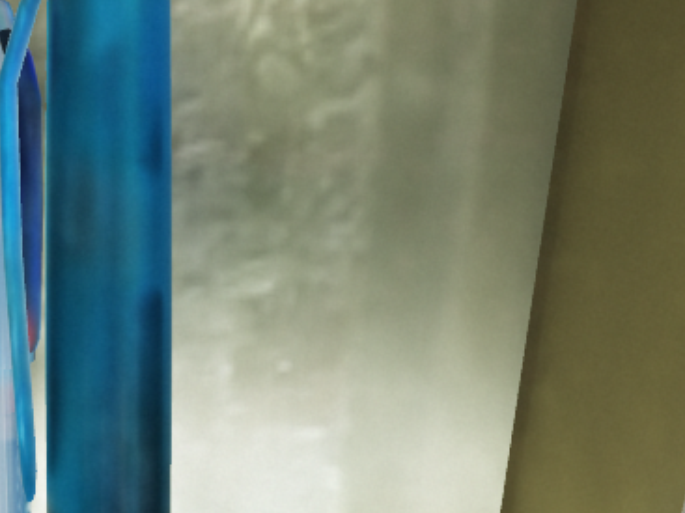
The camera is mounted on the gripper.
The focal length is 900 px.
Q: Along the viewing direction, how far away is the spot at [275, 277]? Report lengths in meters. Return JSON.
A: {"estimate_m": 0.145}
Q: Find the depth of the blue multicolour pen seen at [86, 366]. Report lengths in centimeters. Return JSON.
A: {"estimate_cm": 8.0}
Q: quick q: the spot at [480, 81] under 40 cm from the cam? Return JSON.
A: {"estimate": true}
